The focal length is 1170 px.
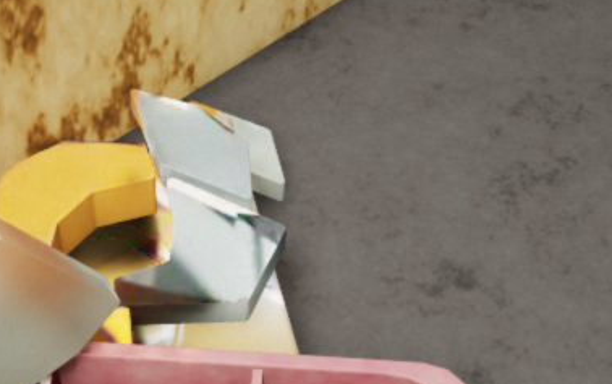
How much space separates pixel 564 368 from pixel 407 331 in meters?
0.07

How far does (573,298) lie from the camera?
560mm

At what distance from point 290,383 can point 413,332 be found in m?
0.17

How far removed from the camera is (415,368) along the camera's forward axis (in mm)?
373

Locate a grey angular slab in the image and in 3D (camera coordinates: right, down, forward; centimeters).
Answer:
(227, 282), at (-3.2, 3.7, 47.5)

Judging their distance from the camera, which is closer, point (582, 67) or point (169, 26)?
point (169, 26)

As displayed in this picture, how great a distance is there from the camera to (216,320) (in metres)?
0.47

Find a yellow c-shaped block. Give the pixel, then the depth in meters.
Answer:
(29, 200), 0.492 meters

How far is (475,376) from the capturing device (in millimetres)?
524

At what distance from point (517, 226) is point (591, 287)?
51 mm

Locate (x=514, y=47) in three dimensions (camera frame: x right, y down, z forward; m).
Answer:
(0.124, -0.086, 0.702)

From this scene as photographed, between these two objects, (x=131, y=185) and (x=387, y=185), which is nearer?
(x=131, y=185)

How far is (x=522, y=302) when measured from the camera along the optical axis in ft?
1.83

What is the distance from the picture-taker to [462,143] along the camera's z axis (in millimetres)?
638

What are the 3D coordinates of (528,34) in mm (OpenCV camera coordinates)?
(135, -95, 712)

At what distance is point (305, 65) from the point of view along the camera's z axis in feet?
2.23

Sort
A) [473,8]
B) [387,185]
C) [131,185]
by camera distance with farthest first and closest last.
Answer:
[473,8] → [387,185] → [131,185]

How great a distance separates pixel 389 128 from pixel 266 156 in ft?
0.26

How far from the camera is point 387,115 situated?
652mm
